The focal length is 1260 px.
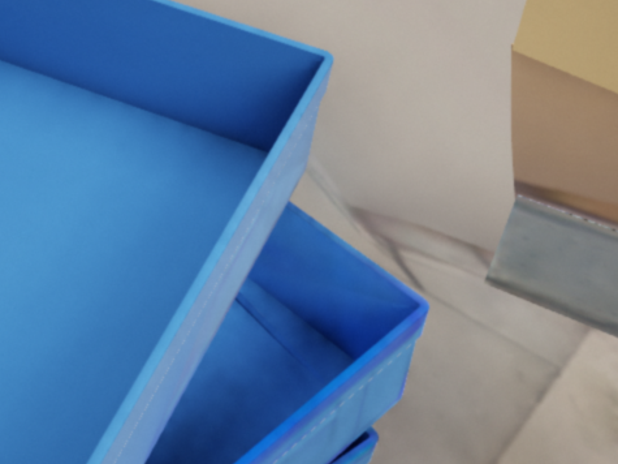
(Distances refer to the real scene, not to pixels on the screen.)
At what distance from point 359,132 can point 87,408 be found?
549 millimetres

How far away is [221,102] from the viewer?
87.5cm

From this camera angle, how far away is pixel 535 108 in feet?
2.79

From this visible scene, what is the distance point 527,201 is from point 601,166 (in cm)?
7.0

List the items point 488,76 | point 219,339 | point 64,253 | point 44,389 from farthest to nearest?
1. point 488,76
2. point 219,339
3. point 64,253
4. point 44,389

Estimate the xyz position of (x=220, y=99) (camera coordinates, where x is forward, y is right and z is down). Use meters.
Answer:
(0.874, -0.061, -0.092)

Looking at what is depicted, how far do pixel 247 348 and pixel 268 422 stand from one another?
6.4cm

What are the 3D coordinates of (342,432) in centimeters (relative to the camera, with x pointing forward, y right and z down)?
(83.0, 2.2, 13.0)

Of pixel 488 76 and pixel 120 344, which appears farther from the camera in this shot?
pixel 488 76

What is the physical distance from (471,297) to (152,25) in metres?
0.38

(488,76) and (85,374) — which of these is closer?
(85,374)

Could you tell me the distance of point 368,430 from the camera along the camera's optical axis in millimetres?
865

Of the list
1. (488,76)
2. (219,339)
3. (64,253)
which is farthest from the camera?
(488,76)

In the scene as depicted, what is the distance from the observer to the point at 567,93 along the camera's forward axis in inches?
32.62

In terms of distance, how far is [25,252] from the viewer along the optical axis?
0.80m

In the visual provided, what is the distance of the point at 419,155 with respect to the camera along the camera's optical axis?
1191mm

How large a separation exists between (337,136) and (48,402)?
1.773 feet

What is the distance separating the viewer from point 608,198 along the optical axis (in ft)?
2.81

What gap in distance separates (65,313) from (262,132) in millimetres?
200

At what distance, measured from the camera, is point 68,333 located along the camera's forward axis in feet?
2.49

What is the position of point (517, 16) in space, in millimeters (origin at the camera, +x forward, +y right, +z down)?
(1367, 226, -233)

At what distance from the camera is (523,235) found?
91.8cm
